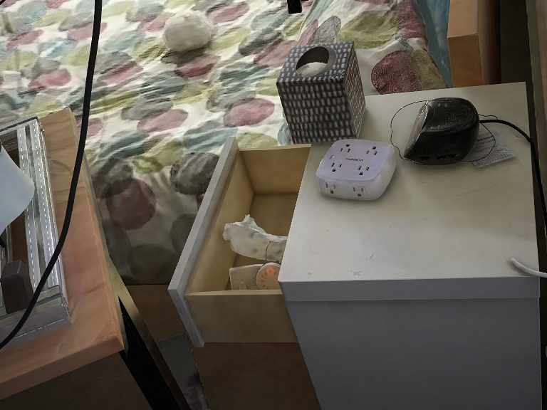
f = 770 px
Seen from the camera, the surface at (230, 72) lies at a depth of 7.0 ft.
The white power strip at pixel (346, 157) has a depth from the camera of 4.0 ft.
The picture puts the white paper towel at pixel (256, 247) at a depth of 4.4 ft.
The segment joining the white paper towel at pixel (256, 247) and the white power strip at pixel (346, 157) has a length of 0.8 ft.
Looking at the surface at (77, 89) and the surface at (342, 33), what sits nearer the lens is the surface at (342, 33).
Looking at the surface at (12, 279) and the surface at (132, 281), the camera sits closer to the surface at (12, 279).
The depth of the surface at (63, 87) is 7.5 ft.
